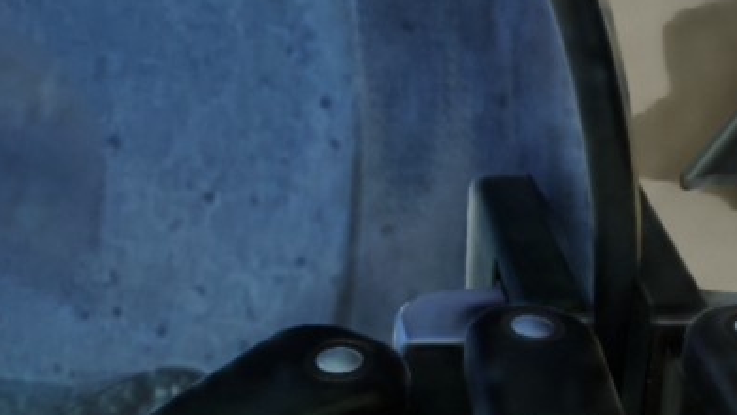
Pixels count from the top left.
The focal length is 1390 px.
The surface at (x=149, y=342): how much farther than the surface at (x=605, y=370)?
10.6 cm

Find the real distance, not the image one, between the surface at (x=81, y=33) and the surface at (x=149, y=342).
5.1 cm

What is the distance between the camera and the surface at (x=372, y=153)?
20.0 cm

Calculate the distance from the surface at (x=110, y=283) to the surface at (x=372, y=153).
5.4 cm

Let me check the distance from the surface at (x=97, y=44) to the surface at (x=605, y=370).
12.0 cm

